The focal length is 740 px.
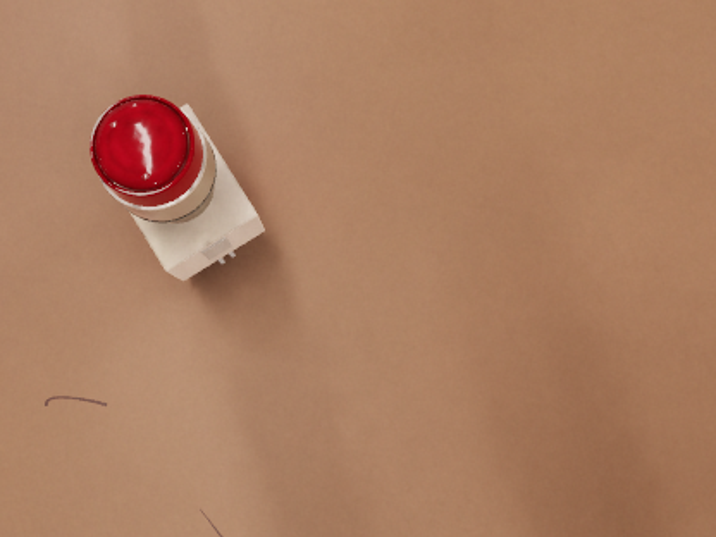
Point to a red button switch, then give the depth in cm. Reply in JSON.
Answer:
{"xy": [167, 141], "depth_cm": 16.6}

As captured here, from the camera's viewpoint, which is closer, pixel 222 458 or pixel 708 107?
pixel 222 458

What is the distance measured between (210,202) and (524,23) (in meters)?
0.13

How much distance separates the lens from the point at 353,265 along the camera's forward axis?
244 mm

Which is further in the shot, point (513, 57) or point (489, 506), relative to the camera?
point (513, 57)

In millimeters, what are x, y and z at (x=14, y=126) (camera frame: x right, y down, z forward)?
(-115, -47, 246)

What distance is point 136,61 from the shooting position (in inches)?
9.87

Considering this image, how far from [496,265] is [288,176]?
0.07 metres

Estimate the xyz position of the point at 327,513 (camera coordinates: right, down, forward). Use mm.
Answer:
(-10, 77, 232)

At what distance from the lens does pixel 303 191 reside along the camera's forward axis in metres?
0.25

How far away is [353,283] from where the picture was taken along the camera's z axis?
24.3cm

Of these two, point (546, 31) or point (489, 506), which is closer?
point (489, 506)

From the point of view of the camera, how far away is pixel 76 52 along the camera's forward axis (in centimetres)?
25.0

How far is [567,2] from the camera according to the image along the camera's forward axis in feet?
0.86

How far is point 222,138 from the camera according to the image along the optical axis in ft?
0.82

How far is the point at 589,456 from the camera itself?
23.9 cm

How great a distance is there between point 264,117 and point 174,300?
0.07m

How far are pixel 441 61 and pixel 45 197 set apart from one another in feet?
0.46
